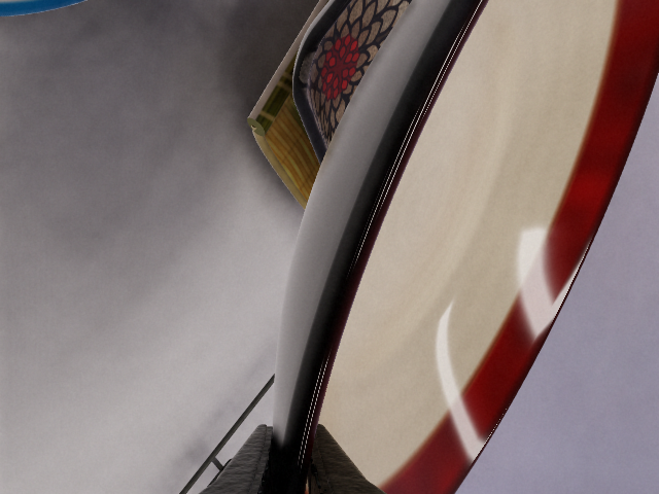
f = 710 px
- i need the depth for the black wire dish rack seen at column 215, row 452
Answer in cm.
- Approximately 41.9 centimeters.
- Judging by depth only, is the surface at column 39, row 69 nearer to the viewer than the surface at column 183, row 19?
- Yes
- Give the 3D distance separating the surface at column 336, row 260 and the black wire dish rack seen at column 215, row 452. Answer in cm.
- ~35.1 centimeters
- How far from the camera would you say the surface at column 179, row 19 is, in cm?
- 27.7 centimeters or so.
